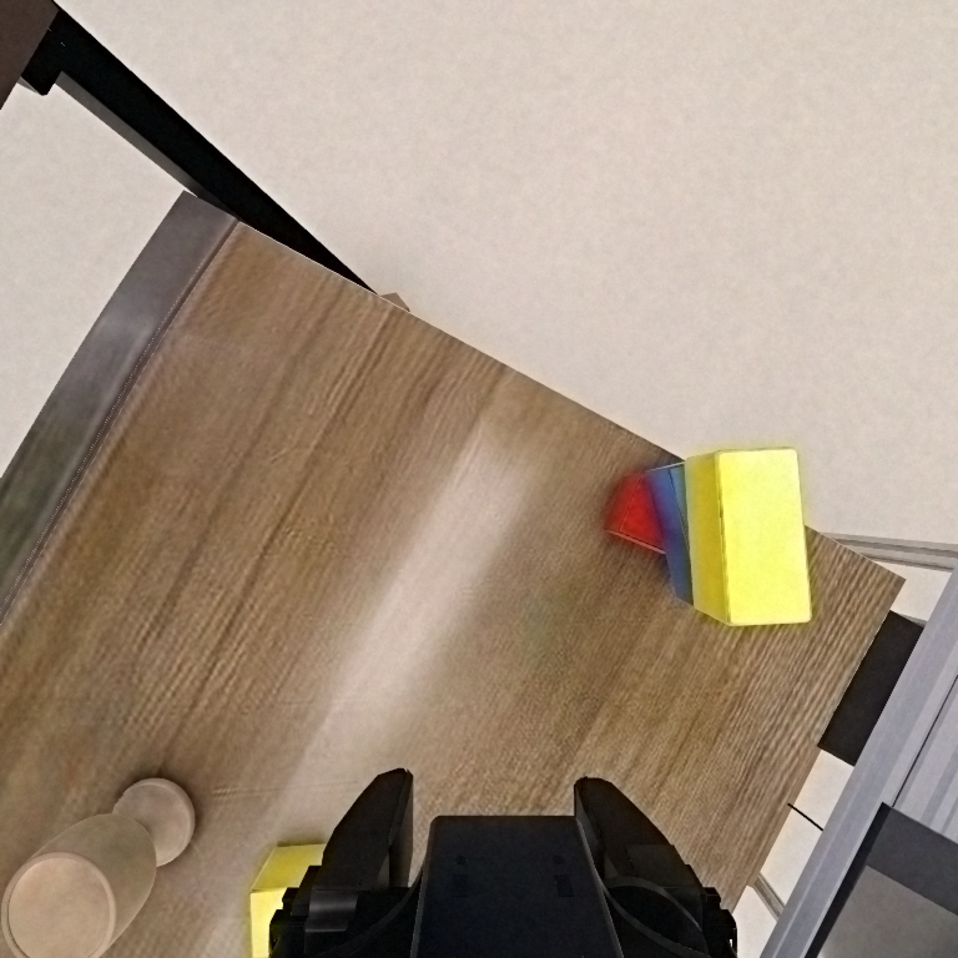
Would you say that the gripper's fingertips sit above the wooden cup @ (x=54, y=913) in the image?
Yep.

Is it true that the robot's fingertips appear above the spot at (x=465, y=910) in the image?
Yep.

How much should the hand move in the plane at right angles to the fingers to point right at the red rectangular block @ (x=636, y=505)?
The offset is 6.9cm to the right and 9.5cm up.

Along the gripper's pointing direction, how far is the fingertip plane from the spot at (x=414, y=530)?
Around 10.2cm to go.

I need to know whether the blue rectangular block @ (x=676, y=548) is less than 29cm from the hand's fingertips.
Yep

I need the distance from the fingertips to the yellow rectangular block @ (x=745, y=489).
13.4cm, roughly.

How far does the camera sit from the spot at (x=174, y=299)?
It's 26.1cm away.

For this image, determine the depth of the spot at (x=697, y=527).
18.6cm, roughly.

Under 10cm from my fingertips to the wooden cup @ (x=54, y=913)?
Nope

